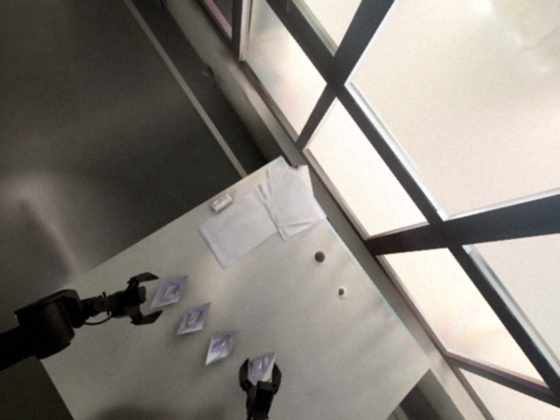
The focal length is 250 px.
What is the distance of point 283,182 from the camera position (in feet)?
3.974

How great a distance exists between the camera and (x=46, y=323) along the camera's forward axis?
1.841 ft

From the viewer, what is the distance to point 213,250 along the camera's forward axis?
1.068 m

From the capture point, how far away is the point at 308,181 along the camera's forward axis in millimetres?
1240

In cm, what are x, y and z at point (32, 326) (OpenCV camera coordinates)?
(-55.1, 26.0, 54.9)

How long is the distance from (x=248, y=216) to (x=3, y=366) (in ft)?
2.671

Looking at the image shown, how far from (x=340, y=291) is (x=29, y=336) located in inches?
40.60

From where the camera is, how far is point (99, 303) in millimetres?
662

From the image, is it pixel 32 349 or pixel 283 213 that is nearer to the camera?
pixel 32 349

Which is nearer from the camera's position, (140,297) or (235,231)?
(140,297)

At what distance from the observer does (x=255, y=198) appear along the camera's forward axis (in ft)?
3.819

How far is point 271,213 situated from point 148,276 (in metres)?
0.561

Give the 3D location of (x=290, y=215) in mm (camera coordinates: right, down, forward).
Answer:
(48, 27, 1176)

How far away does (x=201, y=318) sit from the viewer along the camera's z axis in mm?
988

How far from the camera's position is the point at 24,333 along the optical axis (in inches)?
21.36

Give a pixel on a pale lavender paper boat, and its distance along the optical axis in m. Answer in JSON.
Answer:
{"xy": [226, 340], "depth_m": 0.977}

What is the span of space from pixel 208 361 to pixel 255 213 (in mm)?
617

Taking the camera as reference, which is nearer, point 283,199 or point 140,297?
point 140,297
